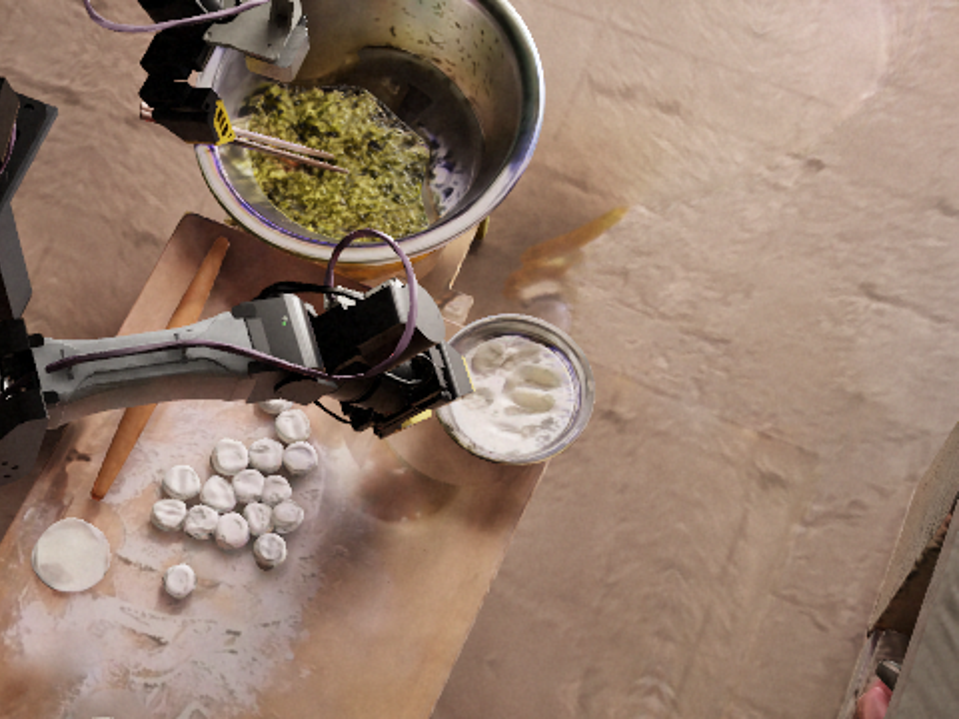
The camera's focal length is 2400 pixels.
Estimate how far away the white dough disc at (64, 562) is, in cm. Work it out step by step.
True size ≈ 7.1 cm
Edges: (44, 584), (98, 529)
Size in pixels = √((98 − 44)² + (584 − 529)²) = 77 px
Distance = focal length × true size / size in pixels = 2400 × 7.1 / 77 = 221.3 cm
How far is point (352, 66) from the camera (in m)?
2.432
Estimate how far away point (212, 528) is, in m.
2.181
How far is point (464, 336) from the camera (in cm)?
222.5
